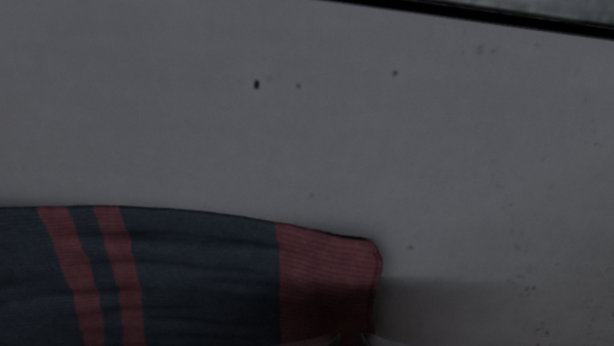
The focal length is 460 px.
[request] Figure out whether point (535, 282) or point (325, 107) is nearer the camera.
[reply] point (325, 107)
[request] What's the range from the camera to point (489, 82) in cm? Just the number.
[reply] 17.5
[request] Looking at this photo, what's the depth of point (114, 173) in cm? Just the number.
[reply] 19.2
[request] I'd like to know the distance between point (489, 82) and point (136, 205). Give it in cm. Just the number.
[reply] 15.0
[request] I'd like the distance from the camera to point (136, 205). Give it in cm. Just the number.
[reply] 19.8
